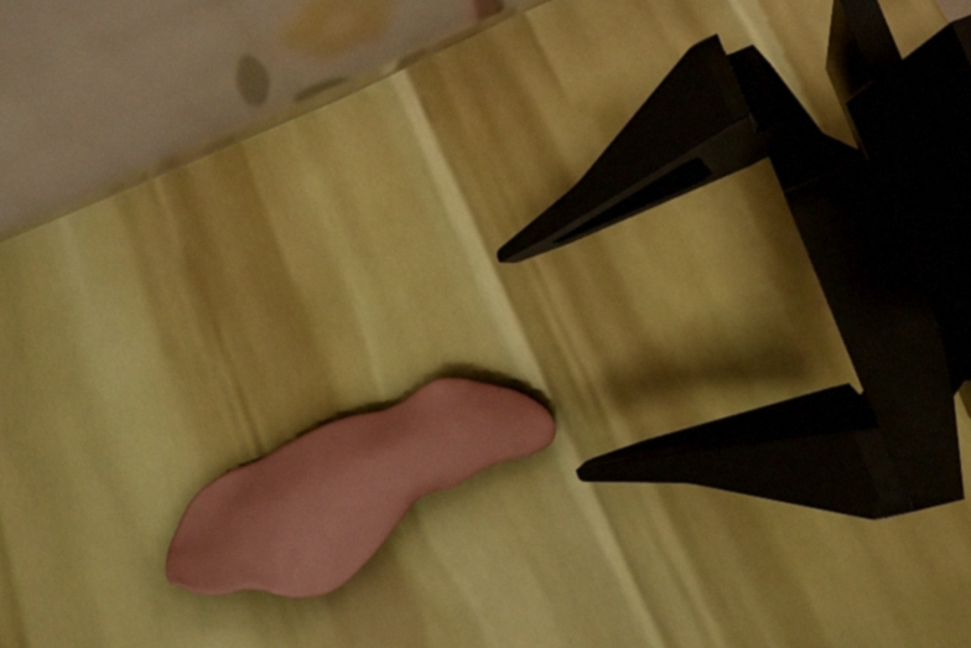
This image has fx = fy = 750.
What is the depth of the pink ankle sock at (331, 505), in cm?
27.3
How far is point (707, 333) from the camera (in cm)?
28.7
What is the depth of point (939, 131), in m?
0.091
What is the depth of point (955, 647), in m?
0.256
